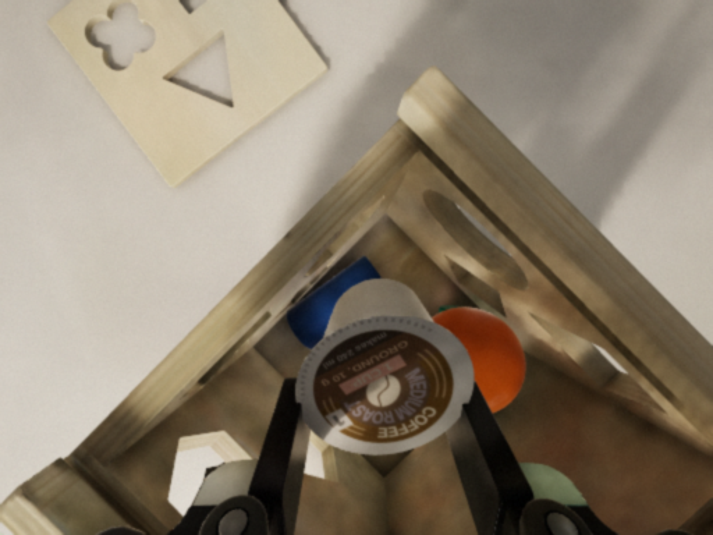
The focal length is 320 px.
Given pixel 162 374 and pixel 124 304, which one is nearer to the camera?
pixel 162 374

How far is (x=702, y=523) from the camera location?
86 mm

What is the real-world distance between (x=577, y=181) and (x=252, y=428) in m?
0.237

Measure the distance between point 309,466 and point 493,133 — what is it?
0.747 feet

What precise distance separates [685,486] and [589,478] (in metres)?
0.027

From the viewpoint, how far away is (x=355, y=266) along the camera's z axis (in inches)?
7.15

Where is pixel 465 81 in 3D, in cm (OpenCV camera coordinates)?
(7.0, -12.0, 20.5)

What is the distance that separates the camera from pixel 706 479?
89mm

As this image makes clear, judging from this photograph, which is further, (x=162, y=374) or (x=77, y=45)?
(x=77, y=45)

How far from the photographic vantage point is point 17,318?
0.709 feet

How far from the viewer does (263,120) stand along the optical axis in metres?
0.209

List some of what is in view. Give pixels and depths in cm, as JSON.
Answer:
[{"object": "wooden sorter lid board", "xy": [152, 109], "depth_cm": 20.5}]

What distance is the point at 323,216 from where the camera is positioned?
85 mm

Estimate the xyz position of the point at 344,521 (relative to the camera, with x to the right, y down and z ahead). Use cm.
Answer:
(-0.5, 11.6, 14.6)

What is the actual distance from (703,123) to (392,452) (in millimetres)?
278

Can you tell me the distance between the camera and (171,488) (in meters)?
0.218

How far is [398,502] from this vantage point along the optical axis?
180 millimetres
